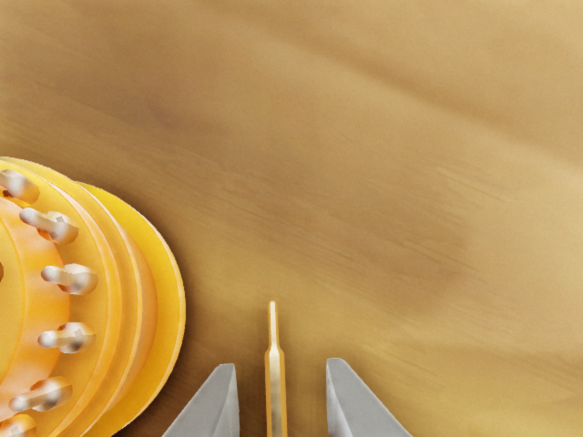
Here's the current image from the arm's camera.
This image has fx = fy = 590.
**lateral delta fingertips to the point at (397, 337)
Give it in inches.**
Right: 1.0 in

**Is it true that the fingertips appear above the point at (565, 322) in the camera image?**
Nope

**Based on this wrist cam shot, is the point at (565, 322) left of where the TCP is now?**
Nope

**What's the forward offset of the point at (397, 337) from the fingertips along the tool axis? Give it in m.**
Approx. 0.014 m

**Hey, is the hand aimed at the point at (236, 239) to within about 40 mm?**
Yep

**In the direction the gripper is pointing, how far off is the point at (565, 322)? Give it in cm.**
Approx. 1.5 cm

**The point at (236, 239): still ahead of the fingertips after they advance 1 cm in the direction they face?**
Yep

